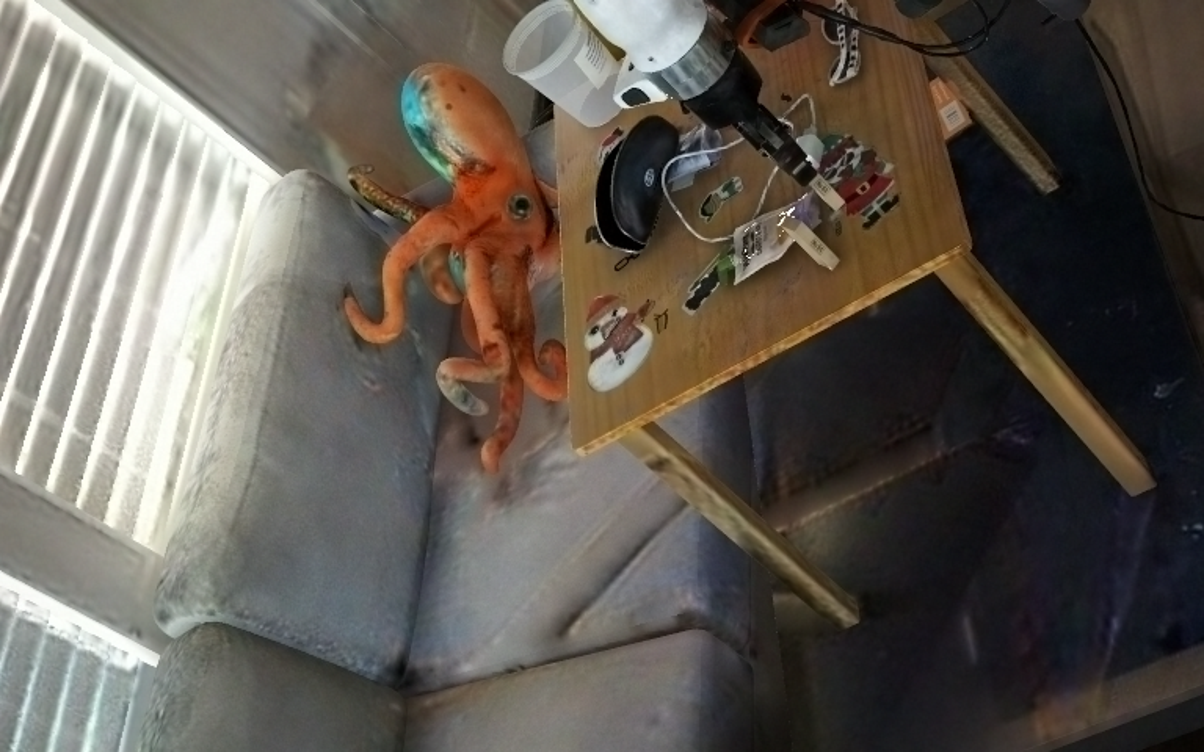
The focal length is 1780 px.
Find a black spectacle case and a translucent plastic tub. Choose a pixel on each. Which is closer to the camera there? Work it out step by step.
Black spectacle case: at (640, 199), depth ≈ 206.5 cm
Translucent plastic tub: at (547, 46), depth ≈ 230.6 cm
Depths: 206.5 < 230.6
Answer: black spectacle case
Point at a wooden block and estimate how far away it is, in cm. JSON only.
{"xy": [820, 249], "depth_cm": 186.4}
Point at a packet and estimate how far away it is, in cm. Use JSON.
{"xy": [759, 238], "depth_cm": 195.5}
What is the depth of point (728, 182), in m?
2.07
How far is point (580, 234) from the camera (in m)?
2.21
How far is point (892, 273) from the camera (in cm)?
182.4
